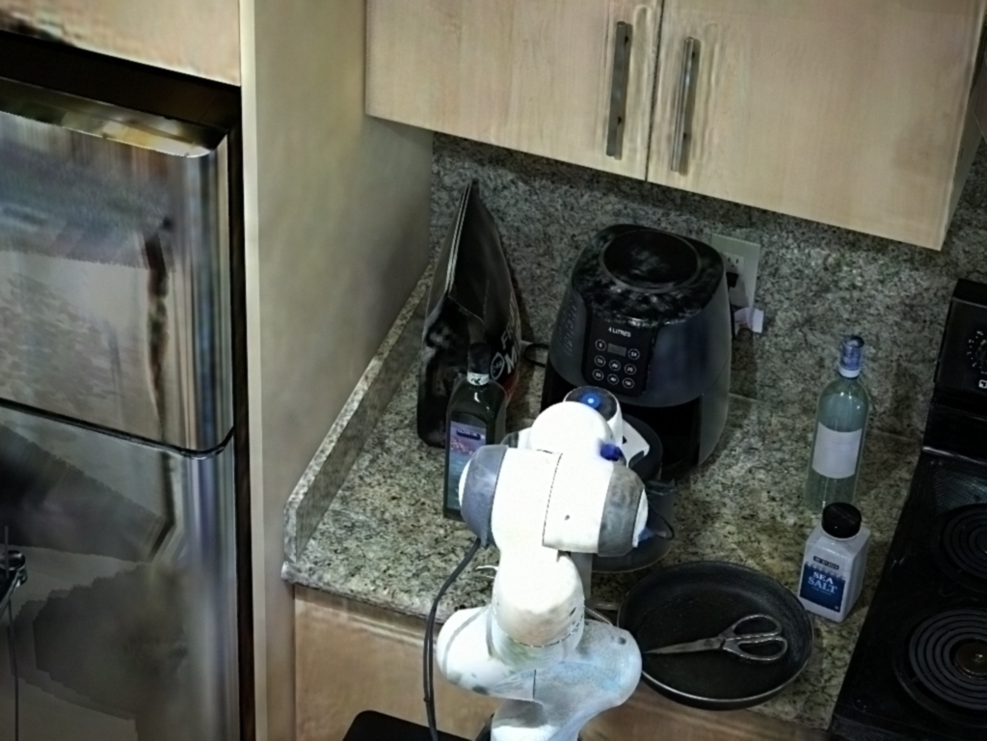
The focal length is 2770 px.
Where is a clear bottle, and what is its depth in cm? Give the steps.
Pixel: (836, 430)
Endpoints: (813, 428), (864, 437)
Size in pixels = sqrt((864 - 813)**2 + (437 - 428)**2) = 52 px
Real size ~ 7.4 cm
Distance = focal length * real size / size in pixels = 2770 * 7.4 / 52 = 394.2 cm
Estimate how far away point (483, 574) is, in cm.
387.3
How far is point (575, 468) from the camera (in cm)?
318.9
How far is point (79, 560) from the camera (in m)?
3.88
